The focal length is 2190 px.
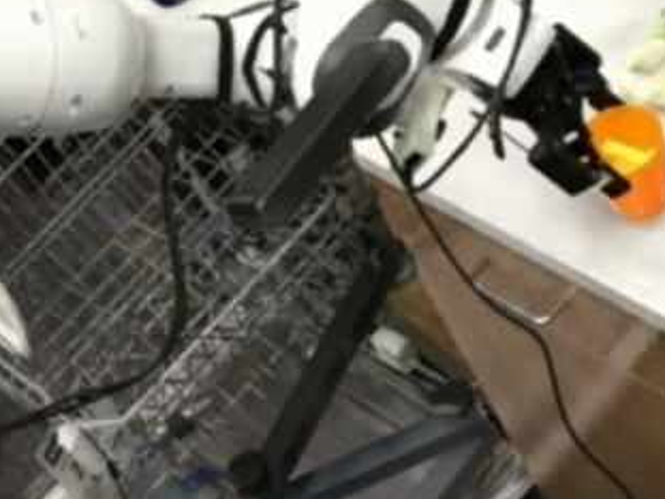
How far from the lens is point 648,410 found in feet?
6.802

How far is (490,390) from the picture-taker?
241.8 centimetres

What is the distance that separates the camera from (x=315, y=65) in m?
1.617

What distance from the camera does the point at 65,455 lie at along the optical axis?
253.4 cm

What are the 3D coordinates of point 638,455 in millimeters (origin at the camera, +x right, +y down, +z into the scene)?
(309, 208, 2204)

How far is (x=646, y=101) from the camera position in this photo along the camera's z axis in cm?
192.1

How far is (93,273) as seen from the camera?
3.397 meters

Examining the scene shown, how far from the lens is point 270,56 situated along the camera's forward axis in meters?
1.669

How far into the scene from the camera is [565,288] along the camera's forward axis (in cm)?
197.7

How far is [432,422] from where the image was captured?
5.084ft

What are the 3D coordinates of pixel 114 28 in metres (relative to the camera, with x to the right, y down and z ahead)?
(-0.150, -0.152, 1.517)
